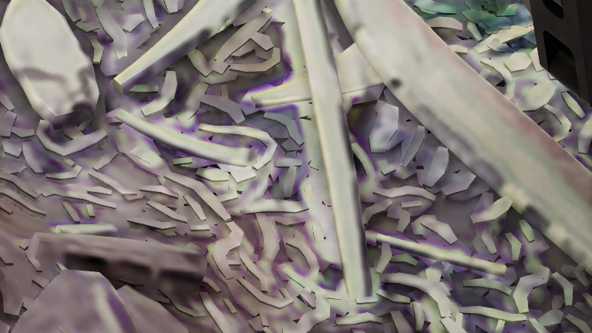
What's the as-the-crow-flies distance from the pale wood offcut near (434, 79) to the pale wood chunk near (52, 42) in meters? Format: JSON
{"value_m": 0.153}

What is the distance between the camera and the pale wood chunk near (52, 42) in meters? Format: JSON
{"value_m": 0.633}

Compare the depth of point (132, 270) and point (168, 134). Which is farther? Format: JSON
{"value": "point (168, 134)"}

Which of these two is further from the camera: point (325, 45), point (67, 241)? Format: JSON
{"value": "point (325, 45)"}

